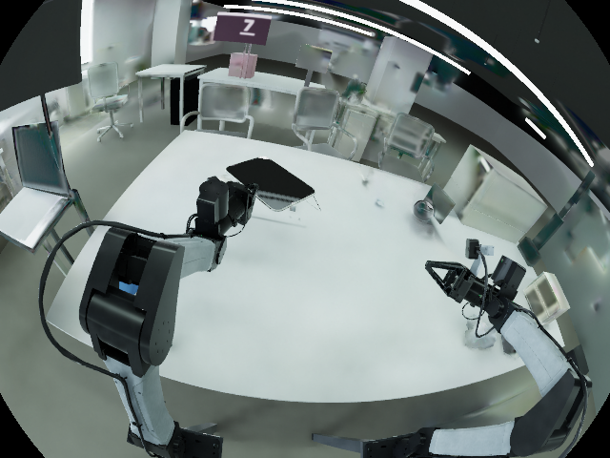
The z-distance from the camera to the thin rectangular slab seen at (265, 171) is 67.2 centimeters.
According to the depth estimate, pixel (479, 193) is 107.0 centimeters from the camera.
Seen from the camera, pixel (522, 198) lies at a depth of 100.9 centimeters.
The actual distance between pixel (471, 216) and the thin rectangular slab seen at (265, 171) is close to 118.3 centimeters.
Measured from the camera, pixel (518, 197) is 100.7 centimeters away.
